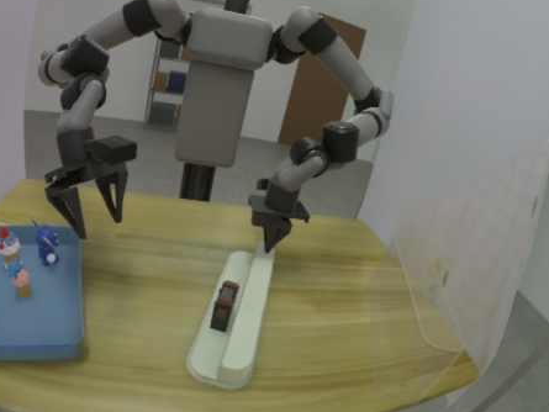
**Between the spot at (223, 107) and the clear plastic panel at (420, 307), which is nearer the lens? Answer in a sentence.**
From the camera's viewpoint, the closer of the clear plastic panel at (420, 307) and the spot at (223, 107) is the clear plastic panel at (420, 307).

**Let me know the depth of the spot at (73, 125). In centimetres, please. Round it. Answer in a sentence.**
The image puts the spot at (73, 125) at a depth of 34 centimetres.

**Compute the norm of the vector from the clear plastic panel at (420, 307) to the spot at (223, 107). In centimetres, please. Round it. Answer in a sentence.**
A string stretched from the clear plastic panel at (420, 307) to the spot at (223, 107) would measure 63 centimetres.

